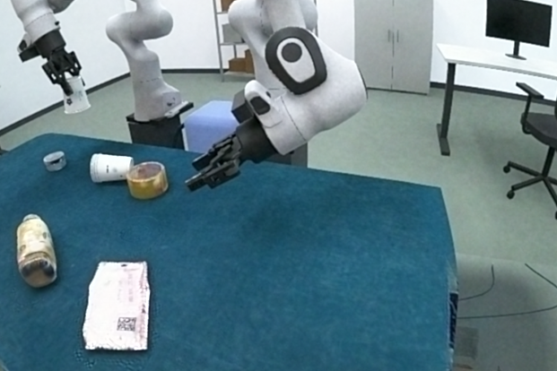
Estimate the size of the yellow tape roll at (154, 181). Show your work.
Actual size ≈ 8.9 cm
Opposite edges: (128, 185), (165, 175)
Size in pixels = √((165 - 128)² + (185 - 175)²) = 38 px
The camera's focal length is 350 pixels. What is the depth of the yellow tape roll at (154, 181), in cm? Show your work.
Depth = focal length × actual size / size in pixels = 350 × 8.9 / 38 = 82.0 cm
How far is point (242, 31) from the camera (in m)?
0.886
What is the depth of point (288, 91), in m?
0.532
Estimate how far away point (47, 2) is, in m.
0.765
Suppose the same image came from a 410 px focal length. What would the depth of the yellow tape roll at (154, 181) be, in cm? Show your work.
Depth = focal length × actual size / size in pixels = 410 × 8.9 / 38 = 96.0 cm
